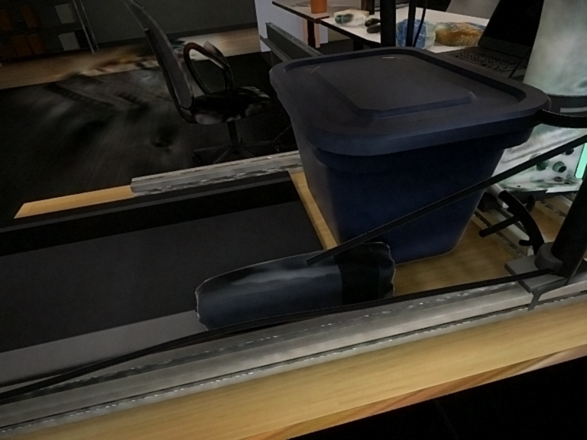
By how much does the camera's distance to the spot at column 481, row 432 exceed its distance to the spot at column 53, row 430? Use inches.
24.8 in.
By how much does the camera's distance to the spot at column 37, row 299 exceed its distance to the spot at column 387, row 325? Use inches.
4.2 in.
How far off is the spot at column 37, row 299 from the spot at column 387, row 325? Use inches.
19.2 in.
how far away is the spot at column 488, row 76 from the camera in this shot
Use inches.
19.0 in.
